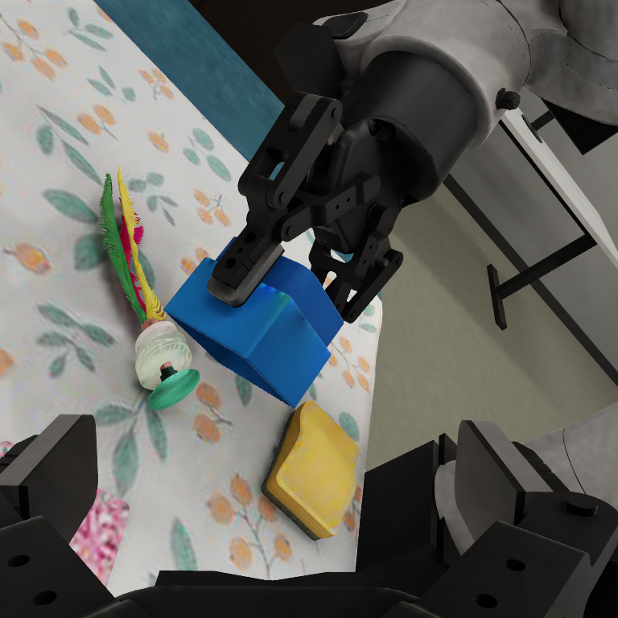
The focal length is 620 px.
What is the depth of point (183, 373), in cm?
40.9
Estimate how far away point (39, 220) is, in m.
0.437
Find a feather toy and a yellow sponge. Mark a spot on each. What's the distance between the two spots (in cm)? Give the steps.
Feather toy: at (152, 360), depth: about 41.3 cm
Yellow sponge: at (319, 462), depth: about 47.8 cm
Gap in the image plane: about 14.2 cm
Depth gap = 47.8 - 41.3 = 6.5 cm
Total distance = sqrt(gap in the image plane^2 + depth gap^2) = sqrt(14.2^2 + 6.5^2) = 15.6 cm
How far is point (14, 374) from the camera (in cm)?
36.1
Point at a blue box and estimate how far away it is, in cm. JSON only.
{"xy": [273, 323], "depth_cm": 28.3}
